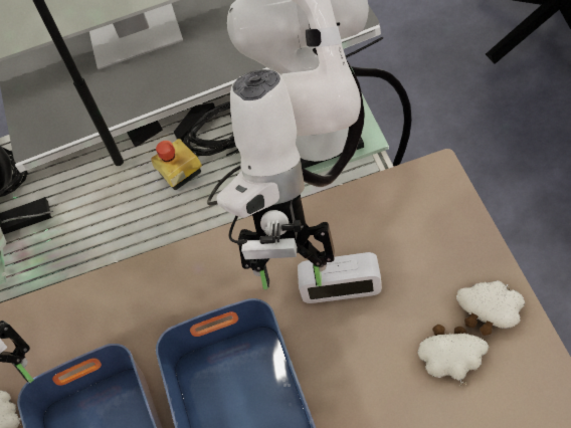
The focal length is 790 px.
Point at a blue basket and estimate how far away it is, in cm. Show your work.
Location: (252, 416)
Opposite edges: (173, 420), (297, 379)
Size in the image = √((297 − 173)² + (420 − 379)²) = 131 px
Actual size ≈ 21.4 cm
Depth = focal length × actual size / size in the image = 790 × 21.4 / 131 = 129.1 cm
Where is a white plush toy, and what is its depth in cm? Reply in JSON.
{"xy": [6, 412], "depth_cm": 132.8}
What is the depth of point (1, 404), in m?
1.33
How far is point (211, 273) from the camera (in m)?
1.43
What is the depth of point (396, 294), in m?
1.34
